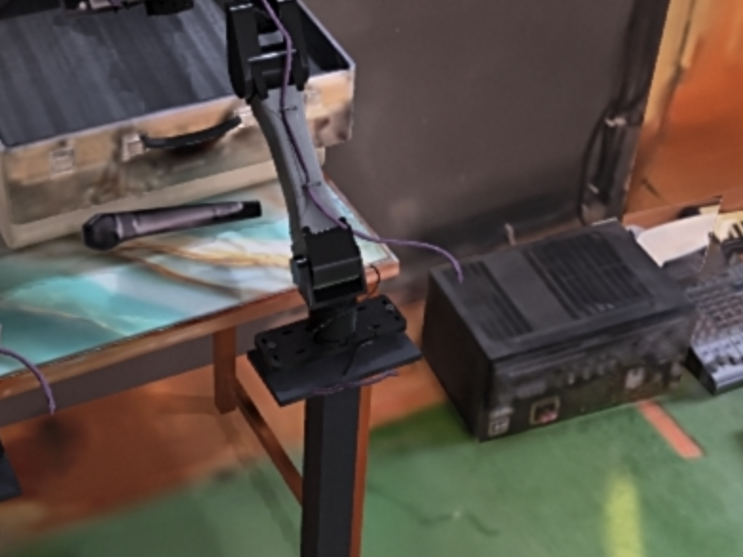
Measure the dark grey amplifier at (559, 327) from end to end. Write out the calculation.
Physical size ≈ 54.7 cm
Edges: (425, 361), (687, 295)
Size in the image = sqrt((687 - 425)^2 + (361 - 295)^2) = 270 px
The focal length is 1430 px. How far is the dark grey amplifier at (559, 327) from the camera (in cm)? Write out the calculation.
Distance = focal length * physical size / size in the image = 1430 * 54.7 / 270 = 289.7 cm
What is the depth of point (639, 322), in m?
2.781
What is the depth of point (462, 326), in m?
2.786
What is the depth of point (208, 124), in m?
1.976
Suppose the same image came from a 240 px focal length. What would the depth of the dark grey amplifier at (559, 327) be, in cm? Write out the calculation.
Distance = focal length * physical size / size in the image = 240 * 54.7 / 270 = 48.6 cm
